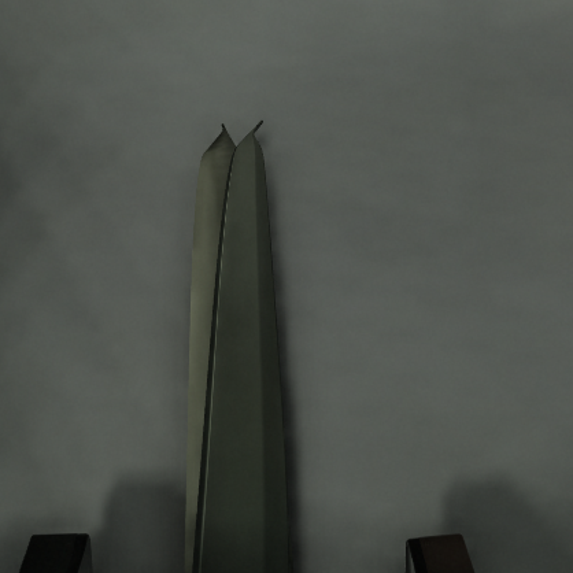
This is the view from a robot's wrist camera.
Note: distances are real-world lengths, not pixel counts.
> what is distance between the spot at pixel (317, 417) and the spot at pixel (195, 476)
Roughly 0.7 inches in a straight line.
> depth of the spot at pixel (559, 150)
The camera is 8.7 inches from the spot at pixel (559, 150).
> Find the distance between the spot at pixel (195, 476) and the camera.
Estimated at 7.8 inches.
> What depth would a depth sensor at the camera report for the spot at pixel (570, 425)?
Close to 8.1 inches.
